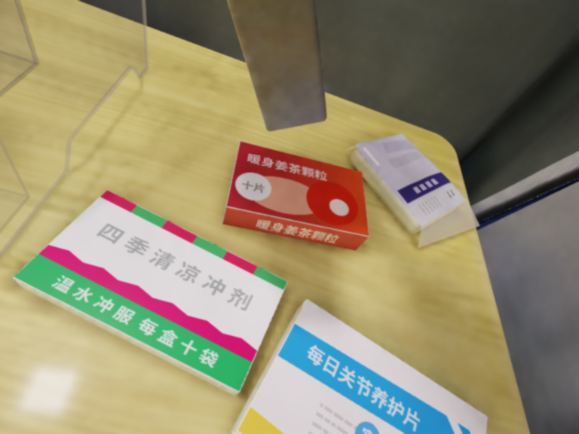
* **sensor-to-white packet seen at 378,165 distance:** 0.294 m
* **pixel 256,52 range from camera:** 0.091 m
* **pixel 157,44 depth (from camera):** 0.334 m
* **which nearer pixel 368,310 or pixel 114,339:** Pixel 114,339
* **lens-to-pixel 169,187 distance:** 0.242 m
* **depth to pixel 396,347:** 0.222 m
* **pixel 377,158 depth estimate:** 0.297 m
